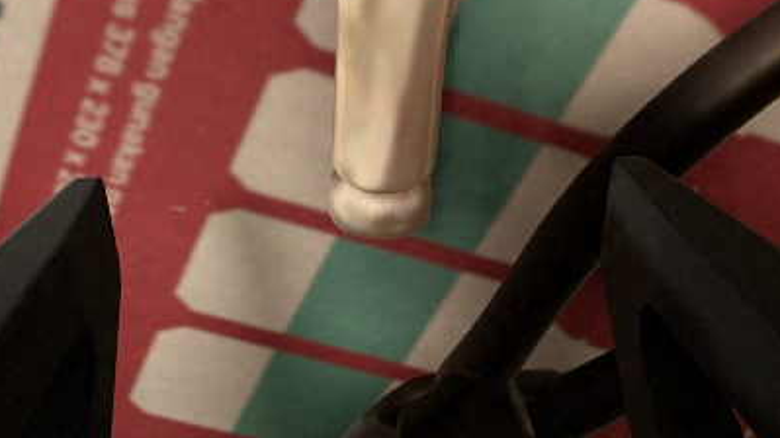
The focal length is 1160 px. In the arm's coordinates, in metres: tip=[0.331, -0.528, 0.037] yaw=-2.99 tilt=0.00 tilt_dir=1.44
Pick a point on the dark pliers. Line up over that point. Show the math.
Dark pliers: pixel (477, 415)
Spot straight below the gripper: (346, 34)
Offset right in the image ≈ 0.020 m
Offset up in the image ≈ -0.075 m
Image right, in the arm's axes = (cos(yaw), sin(yaw)) = (cos(-2.99), sin(-2.99)) = (-0.989, -0.151)
Image up, in the arm's axes = (-sin(yaw), cos(yaw)) = (0.151, -0.989)
Move = offset right × image right + offset up × image up = 0.020 × (-0.989, -0.151) + (-0.075) × (0.151, -0.989) = (-0.031, 0.071) m
Target = tip + move = (0.331, -0.528) + (-0.031, 0.071) = (0.300, -0.457) m
Distance to move = √((-0.031)² + 0.071²) = 0.077 m
Lined up already (within 0.02 m)? 0.077 ≥ 0.02, so no
